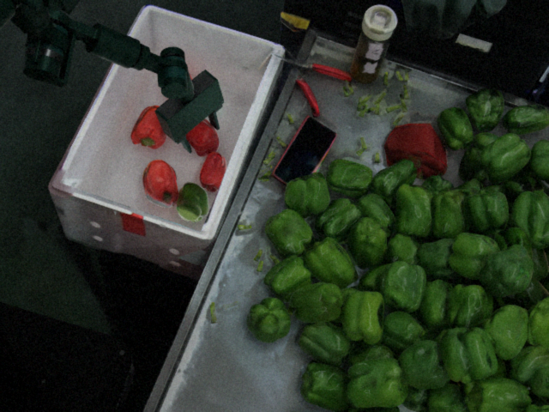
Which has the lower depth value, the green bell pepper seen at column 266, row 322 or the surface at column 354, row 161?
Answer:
When the green bell pepper seen at column 266, row 322 and the surface at column 354, row 161 are compared by distance to the camera, the closer is the green bell pepper seen at column 266, row 322.
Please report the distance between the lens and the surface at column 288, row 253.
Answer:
Measured from the camera, the surface at column 288, row 253 is 1.69 m away.
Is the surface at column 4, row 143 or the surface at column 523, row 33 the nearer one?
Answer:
Between the surface at column 523, row 33 and the surface at column 4, row 143, the nearer to the camera turns out to be the surface at column 523, row 33.
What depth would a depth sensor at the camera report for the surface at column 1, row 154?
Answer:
The distance from the camera to the surface at column 1, row 154 is 2.67 m.
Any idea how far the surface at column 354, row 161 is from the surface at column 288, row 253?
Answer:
In the real scene, the surface at column 354, row 161 and the surface at column 288, row 253 are separated by 0.29 m, point to point.
